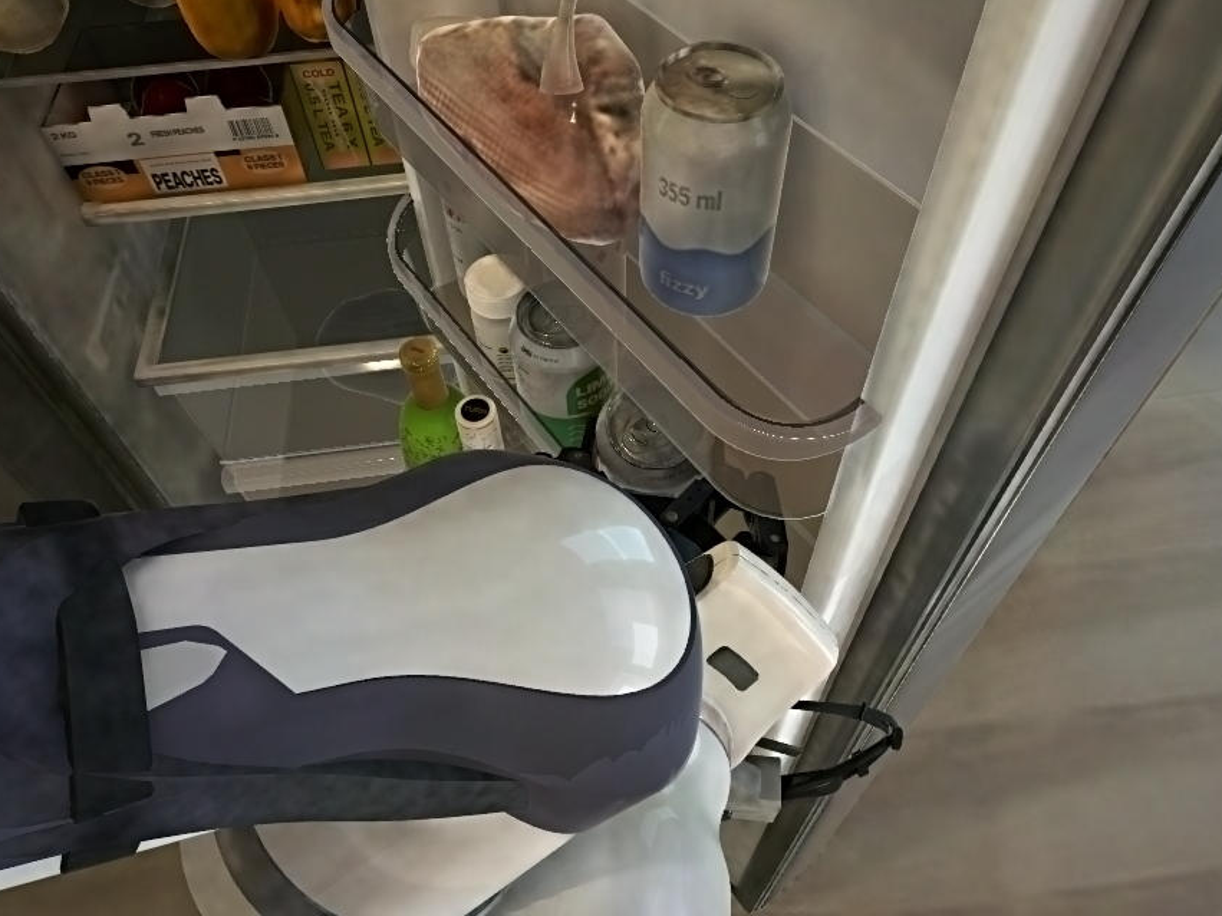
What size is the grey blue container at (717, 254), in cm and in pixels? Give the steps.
Actual size ≈ 12.7 cm
Edge pixels: (713, 315), (717, 40)
Apparent size = √((717 - 713)² + (315 - 40)²) = 275 px
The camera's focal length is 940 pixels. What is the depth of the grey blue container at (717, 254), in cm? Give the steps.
Distance from the camera = focal length × actual size / apparent size = 940 × 12.7 / 275 = 43.4 cm
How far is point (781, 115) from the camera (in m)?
0.393
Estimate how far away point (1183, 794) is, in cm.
134.0
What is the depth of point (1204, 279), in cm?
33.1
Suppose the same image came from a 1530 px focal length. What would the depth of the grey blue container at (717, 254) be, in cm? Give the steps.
Distance from the camera = focal length × actual size / apparent size = 1530 × 12.7 / 275 = 70.7 cm
